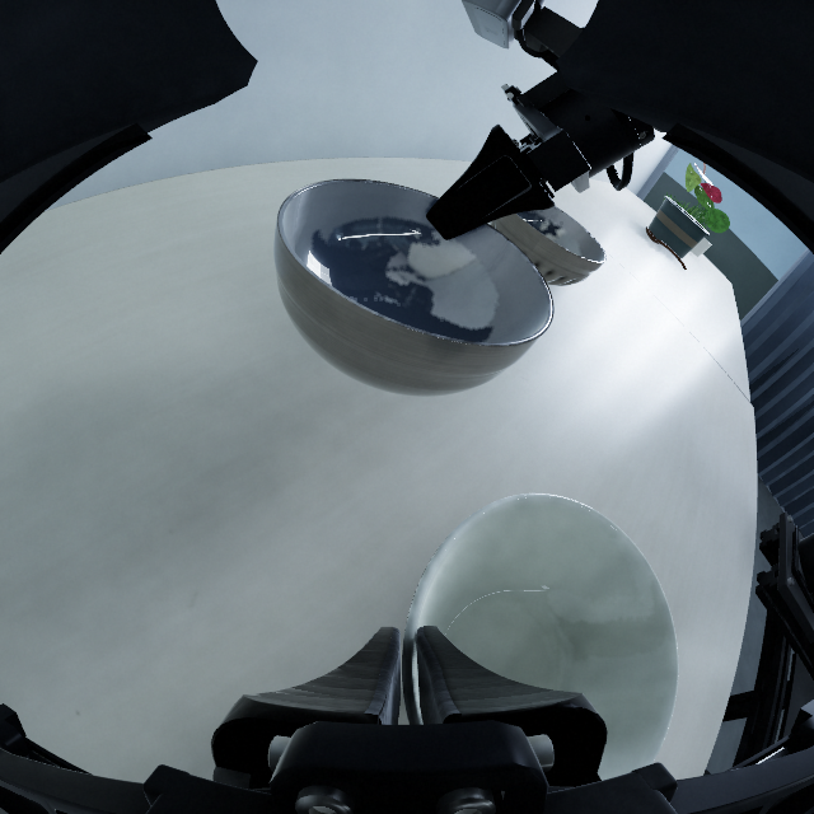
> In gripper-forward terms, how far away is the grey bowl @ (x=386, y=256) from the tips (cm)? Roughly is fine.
~12 centimetres
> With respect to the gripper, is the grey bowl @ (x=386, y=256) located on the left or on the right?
left
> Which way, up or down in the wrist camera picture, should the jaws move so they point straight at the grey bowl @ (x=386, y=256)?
up
